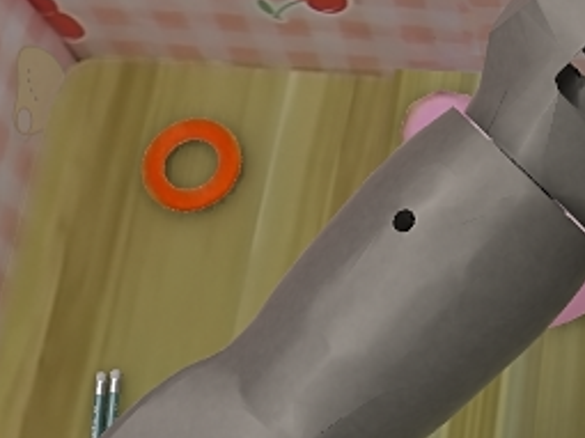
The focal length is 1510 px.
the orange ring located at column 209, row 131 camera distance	1.138 m.
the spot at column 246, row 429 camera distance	0.658 m.
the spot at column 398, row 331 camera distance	0.637 m.
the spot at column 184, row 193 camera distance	1.121 m.
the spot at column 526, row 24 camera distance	0.643 m.
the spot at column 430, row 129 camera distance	0.666 m.
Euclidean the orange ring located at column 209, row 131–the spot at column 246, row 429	0.508 m.
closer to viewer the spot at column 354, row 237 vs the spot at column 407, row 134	The spot at column 354, row 237.
